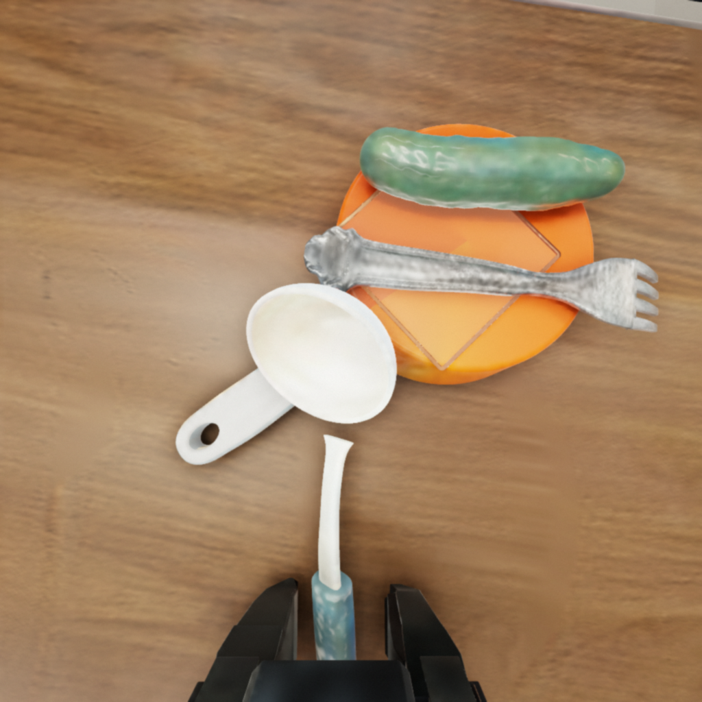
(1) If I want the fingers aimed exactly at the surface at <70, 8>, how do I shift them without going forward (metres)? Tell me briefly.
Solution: Needs 0.123 meters left and 0.252 meters up to point at the surface at <70, 8>.
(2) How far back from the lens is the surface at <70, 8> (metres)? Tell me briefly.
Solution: It's 0.141 meters away.
